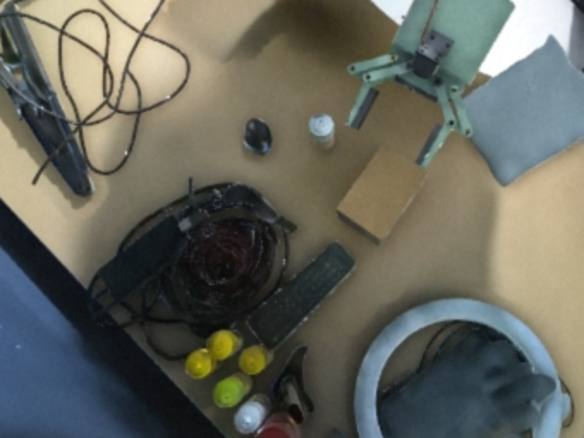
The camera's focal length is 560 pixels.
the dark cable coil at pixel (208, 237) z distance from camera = 27.9 inches
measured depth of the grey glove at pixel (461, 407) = 25.8 inches
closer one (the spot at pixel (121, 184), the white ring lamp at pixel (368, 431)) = the white ring lamp at pixel (368, 431)
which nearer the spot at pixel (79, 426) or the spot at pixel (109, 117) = the spot at pixel (79, 426)
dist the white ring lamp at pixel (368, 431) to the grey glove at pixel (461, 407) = 4.5 inches
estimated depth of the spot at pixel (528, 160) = 27.6 inches
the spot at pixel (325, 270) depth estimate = 27.9 inches
